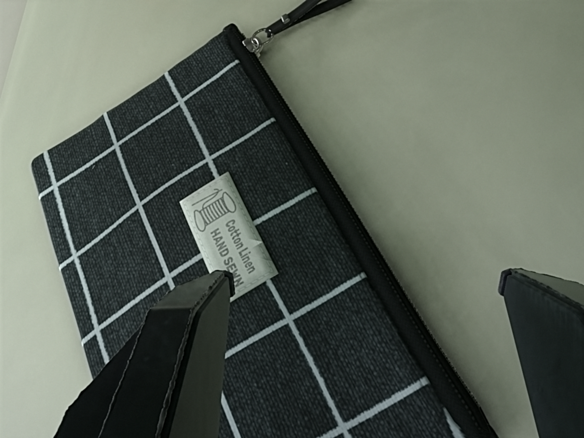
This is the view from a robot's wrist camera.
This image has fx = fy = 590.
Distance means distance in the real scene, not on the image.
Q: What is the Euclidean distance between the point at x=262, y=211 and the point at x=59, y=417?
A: approx. 131 millimetres
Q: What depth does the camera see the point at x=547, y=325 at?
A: approx. 88 millimetres
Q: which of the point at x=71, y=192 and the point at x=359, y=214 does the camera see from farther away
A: the point at x=71, y=192
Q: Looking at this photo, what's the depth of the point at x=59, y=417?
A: approx. 258 millimetres
